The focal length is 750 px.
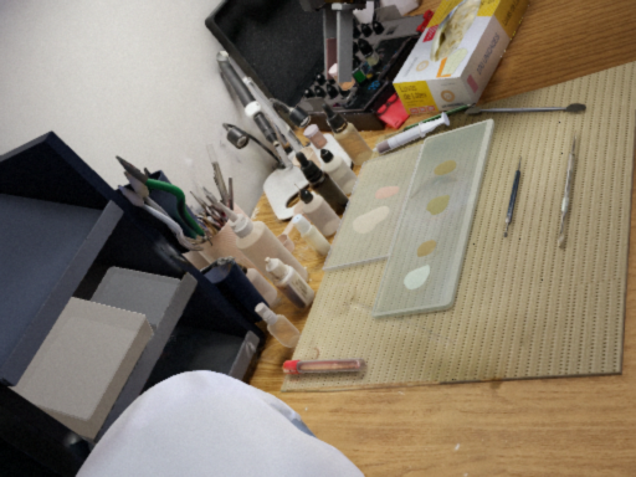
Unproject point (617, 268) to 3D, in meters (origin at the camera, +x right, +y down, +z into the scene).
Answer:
(0.266, 0.027, 0.662)

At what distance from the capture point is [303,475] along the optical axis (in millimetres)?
504

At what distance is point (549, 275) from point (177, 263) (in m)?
0.388

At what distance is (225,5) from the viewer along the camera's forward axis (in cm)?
113.7

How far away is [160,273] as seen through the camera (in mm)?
837

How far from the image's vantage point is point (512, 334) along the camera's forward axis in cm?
68.2

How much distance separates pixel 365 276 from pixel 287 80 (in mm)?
478

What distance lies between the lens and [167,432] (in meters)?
0.592

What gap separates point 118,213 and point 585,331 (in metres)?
0.460

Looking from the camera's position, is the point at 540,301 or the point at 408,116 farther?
the point at 408,116

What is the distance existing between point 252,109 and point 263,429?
0.607 metres

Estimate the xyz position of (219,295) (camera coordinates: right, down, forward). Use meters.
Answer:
(-0.113, 0.065, 0.854)

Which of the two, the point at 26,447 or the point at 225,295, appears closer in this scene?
the point at 26,447

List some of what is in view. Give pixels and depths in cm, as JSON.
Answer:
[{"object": "beige mat", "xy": [569, 326], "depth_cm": 65.2}, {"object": "white lamp stand", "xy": [257, 108], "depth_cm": 105.2}, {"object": "white syringe", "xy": [416, 131], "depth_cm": 98.1}]

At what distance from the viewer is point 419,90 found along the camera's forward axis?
100.9cm

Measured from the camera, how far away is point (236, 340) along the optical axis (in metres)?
0.892

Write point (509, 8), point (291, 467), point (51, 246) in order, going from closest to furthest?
point (291, 467), point (51, 246), point (509, 8)

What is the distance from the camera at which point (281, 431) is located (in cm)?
54.1
